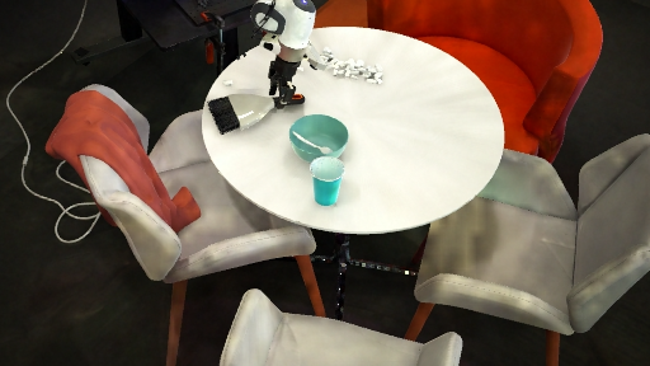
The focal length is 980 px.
What depth would a depth sensor at the camera report for the point at (188, 181) in feet? No need to be exact. Just the number.
10
For this image, determine the depth of the white brush @ (245, 108). (Unit: feet) No need to be exact. Just the number.
10
Guess how far the point at (257, 237) is from the lens. (Unit: feet) No need to be exact. Just the number.
9
If I'm looking through this camera, how far away is the turquoise cup @ (325, 196) in feet? No need to be exact. Just the number.
9
Tell me which of the point at (505, 327) and the point at (444, 145) sits nearer to the lens.
point at (444, 145)
